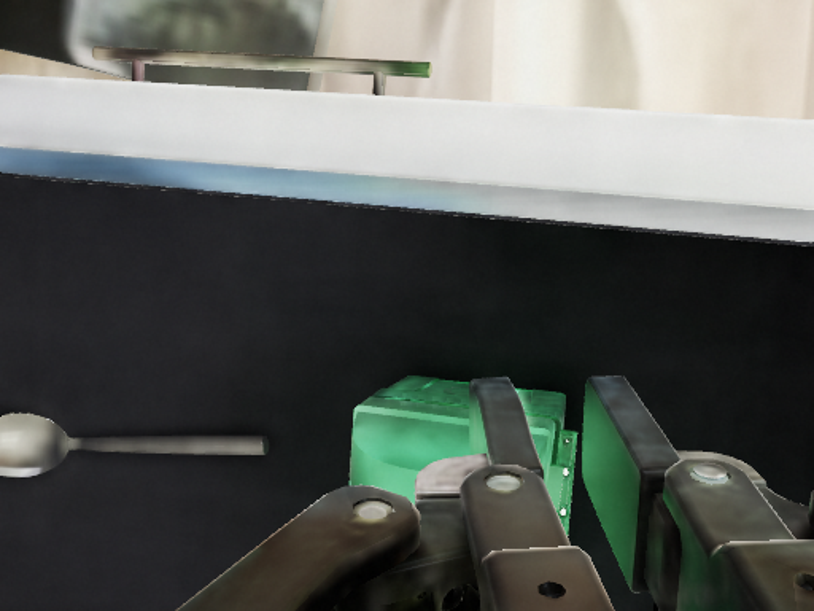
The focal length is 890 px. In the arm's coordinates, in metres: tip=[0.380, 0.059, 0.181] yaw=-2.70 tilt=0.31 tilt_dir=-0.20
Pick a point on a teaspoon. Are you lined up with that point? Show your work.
Teaspoon: pixel (19, 433)
Where the gripper would land: (587, 286)
Error right in the picture ≈ -0.294 m
Error up in the picture ≈ -0.083 m
Picture right, in the arm's axes = (cos(yaw), sin(yaw)) = (cos(-2.70), sin(-2.70)) = (-0.904, -0.427)
Picture up, in the arm's axes = (-sin(yaw), cos(yaw)) = (0.427, -0.904)
Move = error right * picture right + error up * picture up = -0.294 * (-0.904, -0.427) + (-0.083) * (0.427, -0.904) = (0.230, 0.201) m
New position = tip + move = (0.380, 0.059) + (0.230, 0.201) = (0.610, 0.260) m
Distance to move = sqrt(0.230^2 + 0.201^2) = 0.305 m
Lined up (within 0.02 m)? 0.305 >= 0.02, so no
